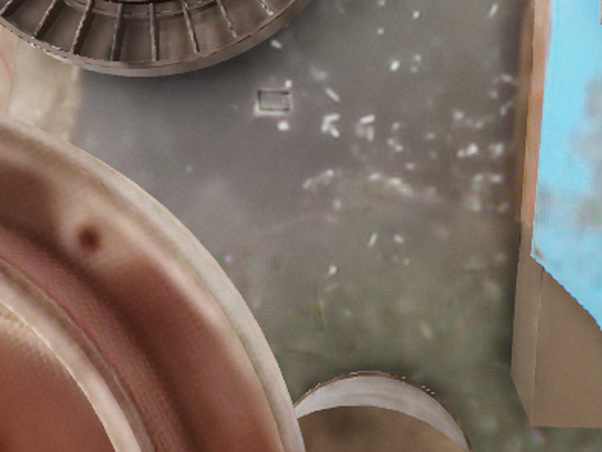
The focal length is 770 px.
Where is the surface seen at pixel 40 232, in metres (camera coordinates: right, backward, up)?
(-0.045, -0.138, -0.001)

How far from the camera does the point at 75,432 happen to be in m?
0.165

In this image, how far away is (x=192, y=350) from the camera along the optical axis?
137mm

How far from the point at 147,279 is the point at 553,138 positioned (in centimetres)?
19.3

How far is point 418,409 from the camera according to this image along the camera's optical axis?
26.5 cm

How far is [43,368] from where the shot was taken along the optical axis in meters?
0.165

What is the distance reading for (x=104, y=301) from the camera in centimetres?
13.7

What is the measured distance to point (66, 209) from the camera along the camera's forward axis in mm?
138

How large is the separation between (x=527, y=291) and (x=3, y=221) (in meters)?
0.219

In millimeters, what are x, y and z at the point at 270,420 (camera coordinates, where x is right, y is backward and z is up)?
(-5, -137, -34)

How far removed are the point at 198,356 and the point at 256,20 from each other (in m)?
0.214

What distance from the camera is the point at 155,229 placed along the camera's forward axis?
0.137 m

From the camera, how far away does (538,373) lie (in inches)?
10.97

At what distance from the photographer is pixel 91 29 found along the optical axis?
33.2cm

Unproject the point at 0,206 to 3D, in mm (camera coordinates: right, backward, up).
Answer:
(-52, -138, 3)
